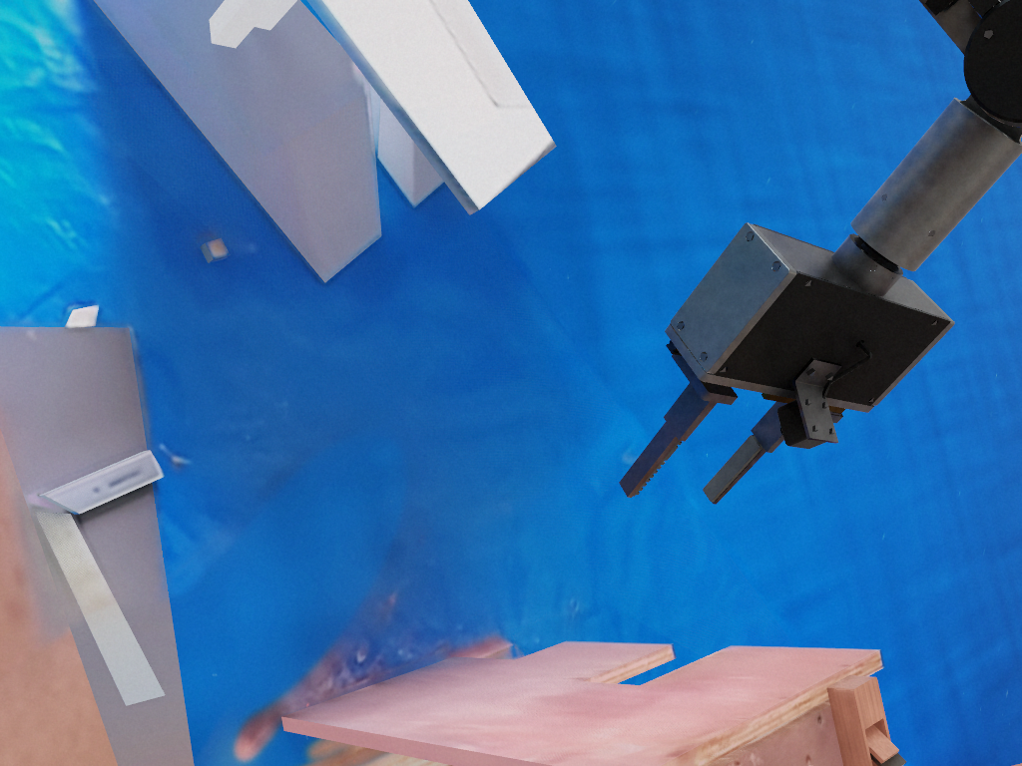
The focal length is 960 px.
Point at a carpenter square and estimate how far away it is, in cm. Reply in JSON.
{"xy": [94, 605], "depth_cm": 106.9}
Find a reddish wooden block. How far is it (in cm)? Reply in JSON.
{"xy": [873, 736], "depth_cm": 86.8}
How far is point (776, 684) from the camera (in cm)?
89.1
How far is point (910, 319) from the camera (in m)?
0.552
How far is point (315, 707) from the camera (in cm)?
119.1
